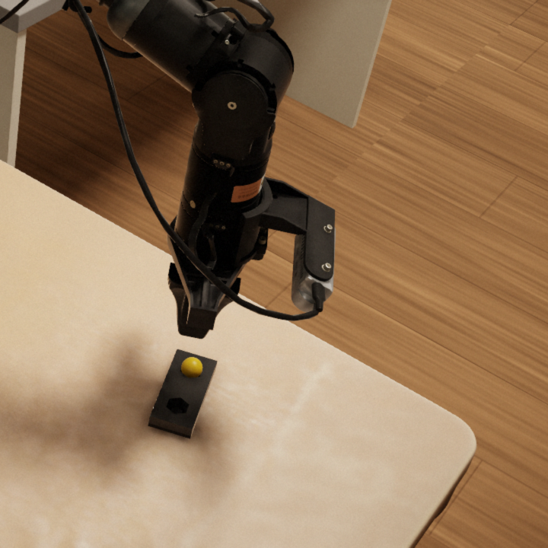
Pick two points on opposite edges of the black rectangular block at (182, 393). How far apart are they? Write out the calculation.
True span ≈ 3.7 cm
Edge pixels: (162, 386), (203, 401)
Span in pixels = √((203 − 162)² + (401 − 386)²) = 44 px
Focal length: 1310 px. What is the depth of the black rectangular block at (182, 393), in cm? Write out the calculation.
Distance from the camera = focal length × true span / span in pixels = 1310 × 3.7 / 44 = 110.2 cm
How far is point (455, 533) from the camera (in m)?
2.01
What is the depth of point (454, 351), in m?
2.33
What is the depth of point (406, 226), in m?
2.58
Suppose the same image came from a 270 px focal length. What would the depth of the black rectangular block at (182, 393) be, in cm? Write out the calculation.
Distance from the camera = focal length × true span / span in pixels = 270 × 3.7 / 44 = 22.7 cm
